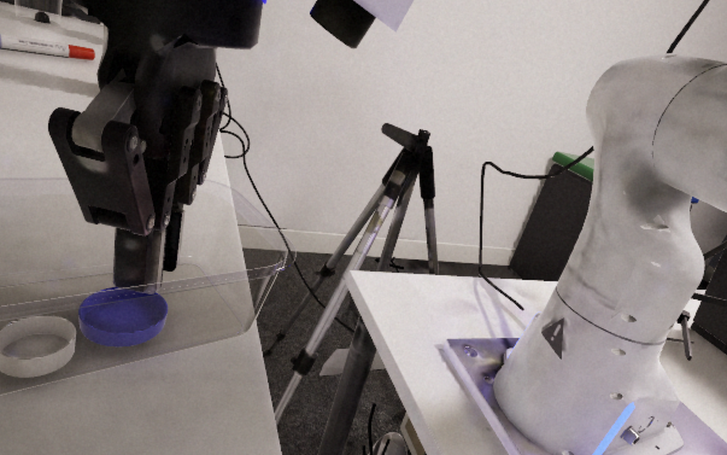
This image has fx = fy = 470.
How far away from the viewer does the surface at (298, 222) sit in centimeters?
221.1 centimetres

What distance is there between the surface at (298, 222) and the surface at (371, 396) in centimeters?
95.5 centimetres

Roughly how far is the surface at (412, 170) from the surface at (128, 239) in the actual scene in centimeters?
70.9 centimetres

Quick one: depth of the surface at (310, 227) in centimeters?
224.4 centimetres

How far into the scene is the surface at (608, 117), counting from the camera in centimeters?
44.5 centimetres

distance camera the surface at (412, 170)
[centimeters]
89.1 centimetres

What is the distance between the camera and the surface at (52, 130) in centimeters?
16.0 centimetres

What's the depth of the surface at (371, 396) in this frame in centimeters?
151.9 centimetres

